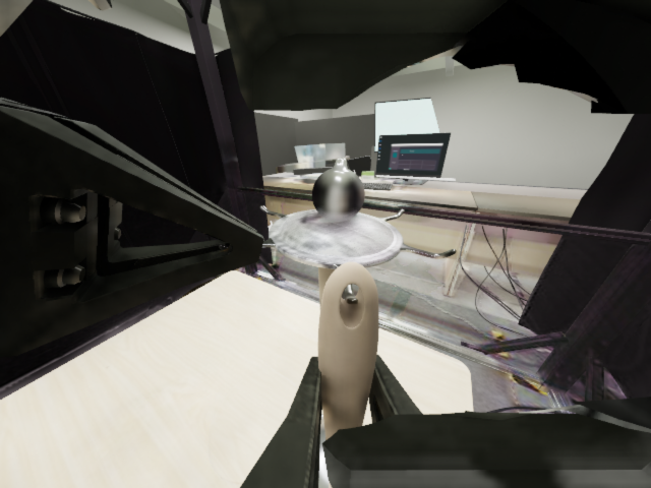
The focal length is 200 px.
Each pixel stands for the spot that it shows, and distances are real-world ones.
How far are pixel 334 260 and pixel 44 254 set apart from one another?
0.093 meters

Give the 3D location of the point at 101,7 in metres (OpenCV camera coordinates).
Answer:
(-0.069, -0.073, 0.062)

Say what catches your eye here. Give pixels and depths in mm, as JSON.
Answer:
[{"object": "utensil stand", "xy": [340, 220], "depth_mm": 120}]

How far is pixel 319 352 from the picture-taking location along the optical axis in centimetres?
7.8

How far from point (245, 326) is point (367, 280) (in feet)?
1.889

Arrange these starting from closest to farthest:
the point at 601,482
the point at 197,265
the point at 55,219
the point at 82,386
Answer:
the point at 601,482, the point at 55,219, the point at 197,265, the point at 82,386

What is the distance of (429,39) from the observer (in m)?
0.015

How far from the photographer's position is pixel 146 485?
290 mm

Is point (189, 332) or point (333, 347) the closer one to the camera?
point (333, 347)

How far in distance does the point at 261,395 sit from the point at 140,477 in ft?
0.605

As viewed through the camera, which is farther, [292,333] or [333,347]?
[292,333]

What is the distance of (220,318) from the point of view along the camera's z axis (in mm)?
572

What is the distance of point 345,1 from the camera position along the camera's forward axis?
0.044 feet

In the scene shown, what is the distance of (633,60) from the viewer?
10mm

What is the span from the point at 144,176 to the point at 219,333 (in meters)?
0.571

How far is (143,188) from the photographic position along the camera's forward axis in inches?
2.55

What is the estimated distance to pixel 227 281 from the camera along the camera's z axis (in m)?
0.734

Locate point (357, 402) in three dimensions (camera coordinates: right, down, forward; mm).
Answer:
(13, 64, 81)
